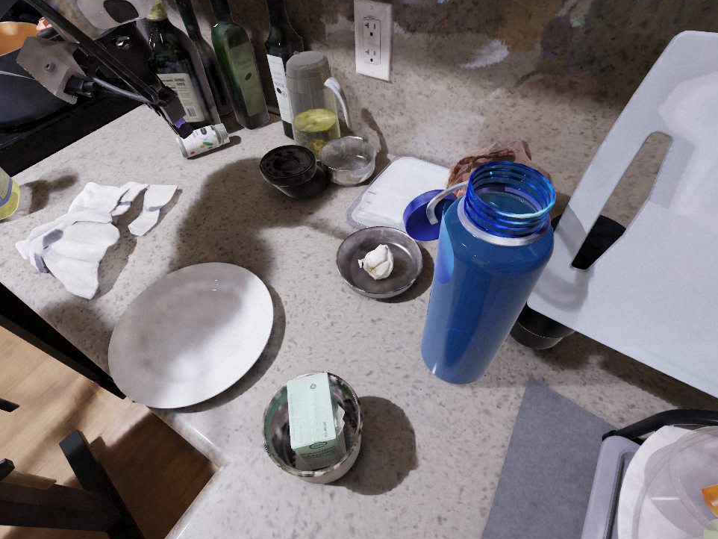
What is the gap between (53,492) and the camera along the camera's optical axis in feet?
2.803

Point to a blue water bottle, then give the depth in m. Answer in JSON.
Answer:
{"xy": [489, 297], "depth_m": 0.300}

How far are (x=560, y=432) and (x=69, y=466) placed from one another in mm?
1513

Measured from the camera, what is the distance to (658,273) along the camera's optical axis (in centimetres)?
27.8

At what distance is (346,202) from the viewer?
2.216ft

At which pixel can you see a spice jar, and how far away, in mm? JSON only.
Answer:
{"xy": [189, 145], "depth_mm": 756}

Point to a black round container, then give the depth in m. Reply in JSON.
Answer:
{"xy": [295, 173], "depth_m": 0.643}

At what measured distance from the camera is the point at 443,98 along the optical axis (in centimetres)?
61.6

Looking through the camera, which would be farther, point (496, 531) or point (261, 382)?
point (261, 382)

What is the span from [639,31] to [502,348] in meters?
0.414

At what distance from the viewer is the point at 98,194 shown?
0.673 meters

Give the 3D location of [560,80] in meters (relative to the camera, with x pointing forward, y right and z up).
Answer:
(0.507, 0.279, 0.262)

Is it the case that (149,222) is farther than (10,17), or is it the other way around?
(10,17)

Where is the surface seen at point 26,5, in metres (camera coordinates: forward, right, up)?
(0.949, -0.869, 0.688)

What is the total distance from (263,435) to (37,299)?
0.474m

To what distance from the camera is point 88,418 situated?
4.317 ft

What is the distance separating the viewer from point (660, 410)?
17.05 inches

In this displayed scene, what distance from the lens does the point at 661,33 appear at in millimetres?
423

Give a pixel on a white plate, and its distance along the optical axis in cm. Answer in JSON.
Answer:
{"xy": [189, 334], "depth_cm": 51.5}

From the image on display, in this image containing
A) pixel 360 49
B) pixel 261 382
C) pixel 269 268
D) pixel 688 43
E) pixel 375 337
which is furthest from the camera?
pixel 360 49

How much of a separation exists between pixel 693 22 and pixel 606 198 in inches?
12.44
